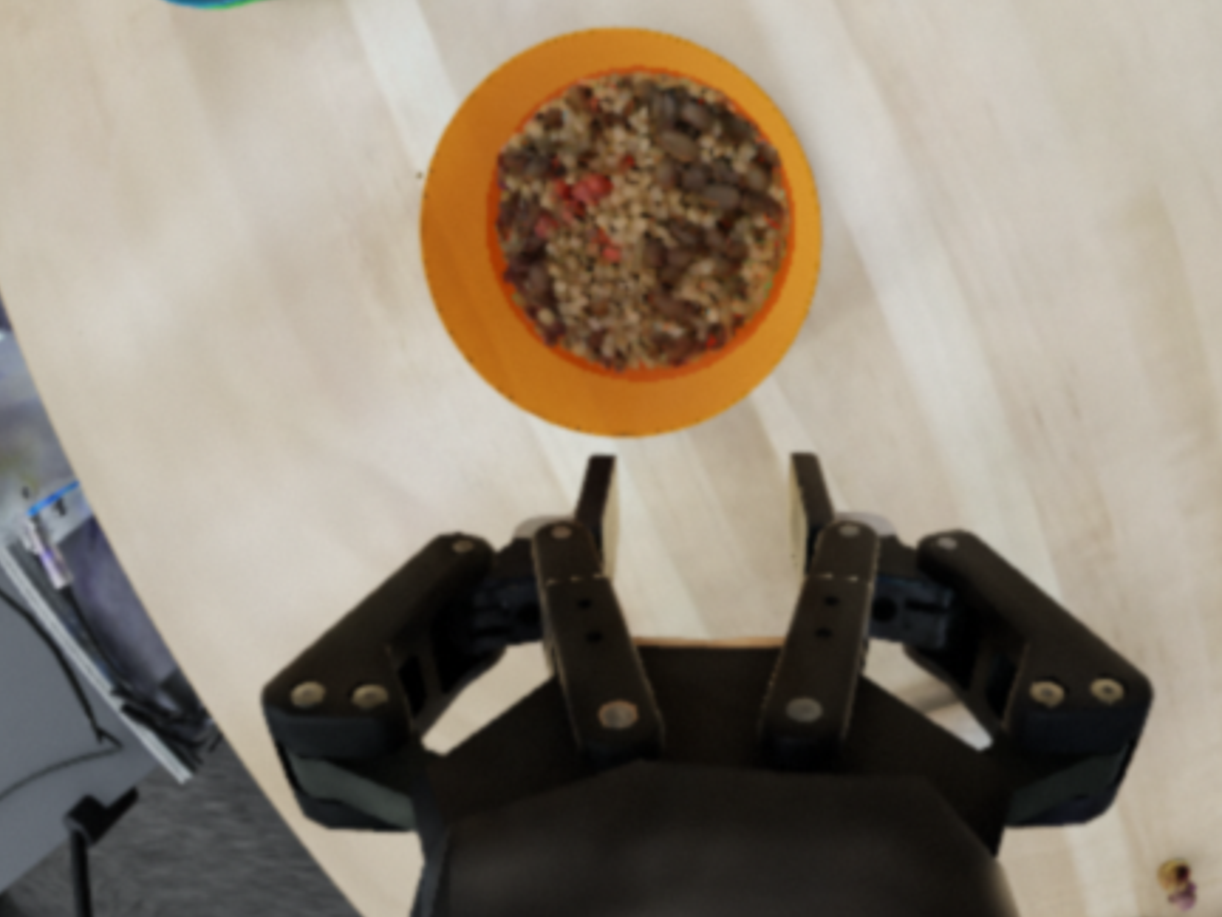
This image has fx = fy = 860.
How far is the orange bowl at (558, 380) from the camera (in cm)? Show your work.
True size ≈ 12.3 cm
Opposite edges: (475, 88), (766, 378)
Size in pixels = √((766 - 475)² + (378 - 88)²) = 411 px
Depth = focal length × true size / size in pixels = 860 × 12.3 / 411 = 25.7 cm
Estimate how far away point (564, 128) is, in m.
0.27
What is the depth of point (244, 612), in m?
0.35
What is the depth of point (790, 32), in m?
0.27
